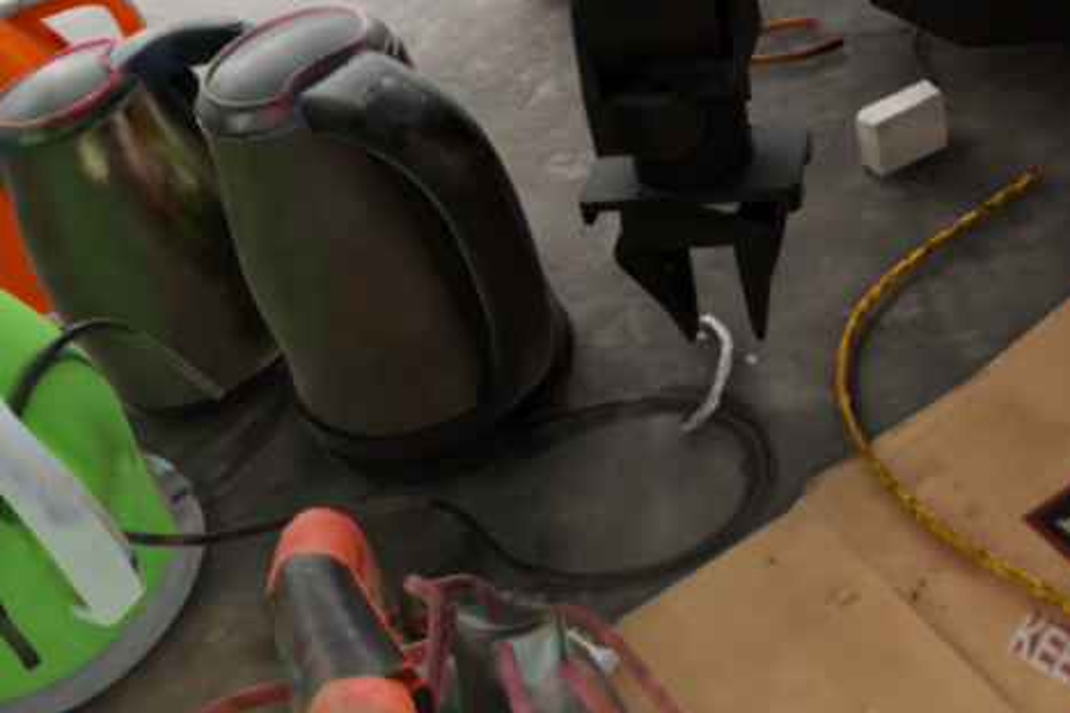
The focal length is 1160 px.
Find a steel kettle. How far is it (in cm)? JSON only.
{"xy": [349, 223], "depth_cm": 53.6}
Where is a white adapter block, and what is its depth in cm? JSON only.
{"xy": [906, 120], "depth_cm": 68.0}
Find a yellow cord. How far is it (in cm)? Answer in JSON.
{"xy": [988, 558], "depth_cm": 47.8}
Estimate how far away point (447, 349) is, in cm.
58.1
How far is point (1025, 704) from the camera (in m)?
0.438
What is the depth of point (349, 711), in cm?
33.3
